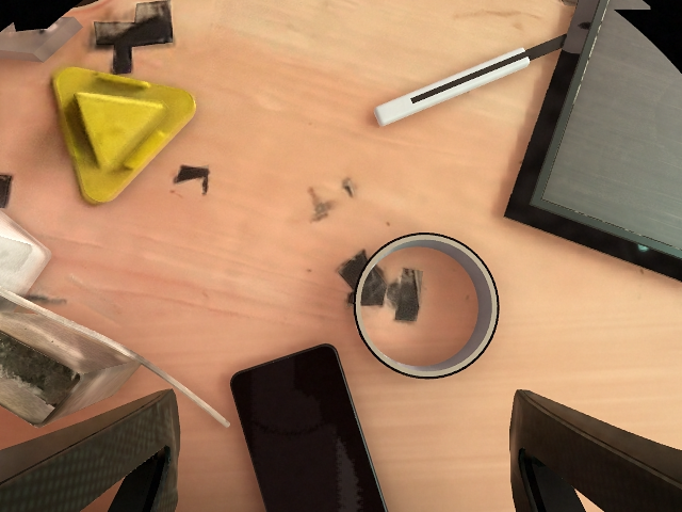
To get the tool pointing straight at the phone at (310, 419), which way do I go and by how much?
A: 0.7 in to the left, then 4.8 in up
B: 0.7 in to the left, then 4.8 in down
B
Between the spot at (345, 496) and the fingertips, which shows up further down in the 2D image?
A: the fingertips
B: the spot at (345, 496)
B
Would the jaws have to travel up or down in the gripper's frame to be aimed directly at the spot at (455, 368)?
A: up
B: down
B
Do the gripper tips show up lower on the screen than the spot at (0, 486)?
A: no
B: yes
A
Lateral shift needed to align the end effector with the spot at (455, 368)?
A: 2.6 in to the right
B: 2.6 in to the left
A
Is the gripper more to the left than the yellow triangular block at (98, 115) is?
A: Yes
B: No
B
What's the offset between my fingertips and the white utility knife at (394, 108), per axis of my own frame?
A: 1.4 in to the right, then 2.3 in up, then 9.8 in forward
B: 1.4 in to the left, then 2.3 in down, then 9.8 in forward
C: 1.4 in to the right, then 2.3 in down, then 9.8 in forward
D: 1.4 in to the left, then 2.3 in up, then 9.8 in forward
A
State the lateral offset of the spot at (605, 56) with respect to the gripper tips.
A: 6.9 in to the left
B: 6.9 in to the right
B
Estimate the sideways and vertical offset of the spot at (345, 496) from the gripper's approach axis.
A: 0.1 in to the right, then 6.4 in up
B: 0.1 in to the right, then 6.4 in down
B
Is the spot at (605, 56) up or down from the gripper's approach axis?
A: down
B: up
B
